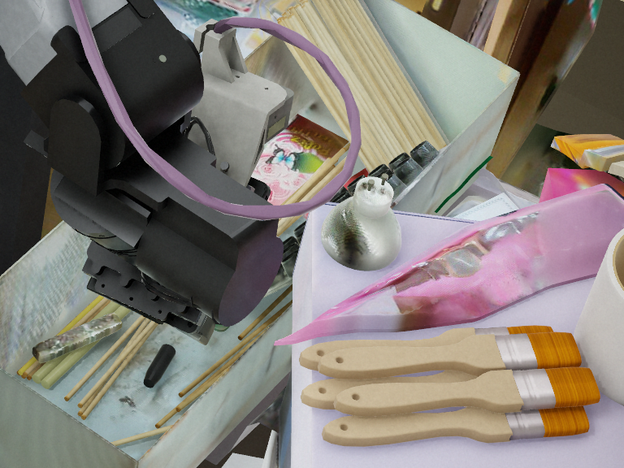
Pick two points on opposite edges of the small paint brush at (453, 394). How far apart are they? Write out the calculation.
True size ~ 15.3 cm
Opposite edges: (333, 403), (597, 384)
Size in the image = sqrt((597 - 333)**2 + (403 - 384)**2) = 265 px
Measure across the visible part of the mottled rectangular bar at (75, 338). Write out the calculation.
True size ~ 6.3 cm
Opposite edges: (34, 356), (120, 319)
Size in the image = sqrt((120 - 34)**2 + (356 - 319)**2) = 94 px
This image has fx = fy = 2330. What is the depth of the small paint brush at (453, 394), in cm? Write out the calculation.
Distance from the camera = focal length * true size / size in the image = 2330 * 15.3 / 265 = 134.5 cm
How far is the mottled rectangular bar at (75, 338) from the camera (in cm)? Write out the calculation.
Distance from the camera = focal length * true size / size in the image = 2330 * 6.3 / 94 = 156.2 cm
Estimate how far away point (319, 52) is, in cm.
132.9
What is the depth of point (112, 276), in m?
1.382
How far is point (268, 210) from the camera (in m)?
1.208
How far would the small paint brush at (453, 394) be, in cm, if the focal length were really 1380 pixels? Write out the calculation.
Distance from the camera = focal length * true size / size in the image = 1380 * 15.3 / 265 = 79.7 cm
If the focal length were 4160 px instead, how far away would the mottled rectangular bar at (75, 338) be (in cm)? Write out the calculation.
Distance from the camera = focal length * true size / size in the image = 4160 * 6.3 / 94 = 278.8 cm
